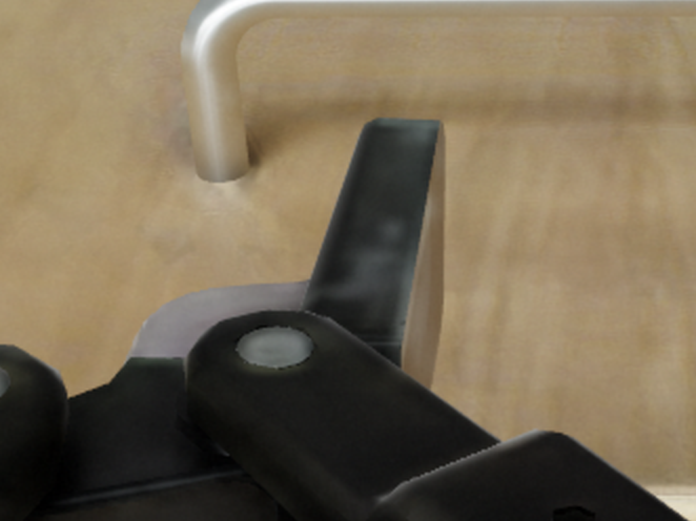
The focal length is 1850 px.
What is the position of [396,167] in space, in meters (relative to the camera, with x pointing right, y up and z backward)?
(0.004, 0.007, -0.148)

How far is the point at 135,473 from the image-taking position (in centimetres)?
11.6

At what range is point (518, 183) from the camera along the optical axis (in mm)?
269

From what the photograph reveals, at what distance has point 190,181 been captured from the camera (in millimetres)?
276

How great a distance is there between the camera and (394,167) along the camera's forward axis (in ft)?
0.484

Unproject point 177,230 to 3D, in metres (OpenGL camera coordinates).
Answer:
(-0.024, 0.004, -0.265)

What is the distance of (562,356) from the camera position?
0.231 m

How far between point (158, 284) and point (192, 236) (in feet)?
0.042

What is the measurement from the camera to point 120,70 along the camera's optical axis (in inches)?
12.23

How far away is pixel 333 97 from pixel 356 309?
0.561 ft

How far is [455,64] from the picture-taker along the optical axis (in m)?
0.304

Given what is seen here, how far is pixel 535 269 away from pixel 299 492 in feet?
0.474

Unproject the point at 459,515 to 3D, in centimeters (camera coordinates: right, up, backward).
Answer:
(0.6, -1.3, -9.5)

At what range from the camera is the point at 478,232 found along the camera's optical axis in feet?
0.846

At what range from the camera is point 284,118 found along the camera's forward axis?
0.957 feet
